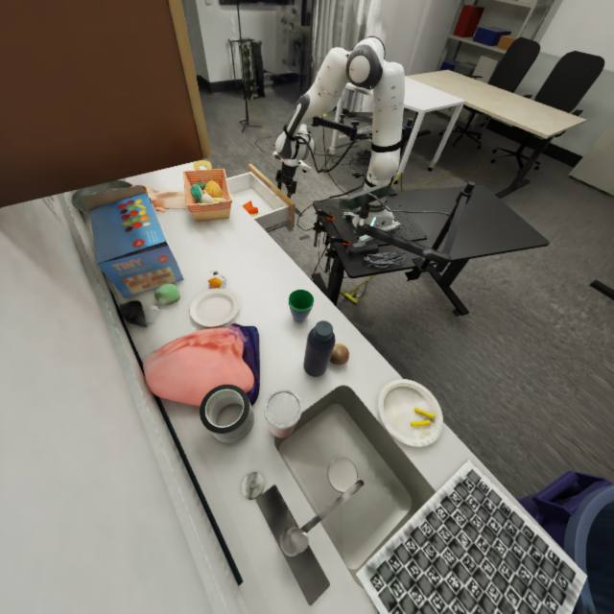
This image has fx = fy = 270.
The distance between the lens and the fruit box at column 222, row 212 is 1174 mm.
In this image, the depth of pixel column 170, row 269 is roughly 923 mm.
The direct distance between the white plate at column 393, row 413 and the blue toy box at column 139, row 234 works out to 932 mm.
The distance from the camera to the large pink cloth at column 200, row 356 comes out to 770 mm.
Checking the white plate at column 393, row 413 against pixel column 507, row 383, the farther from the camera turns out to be pixel column 507, row 383.
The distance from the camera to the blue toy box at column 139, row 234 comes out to 855 mm.
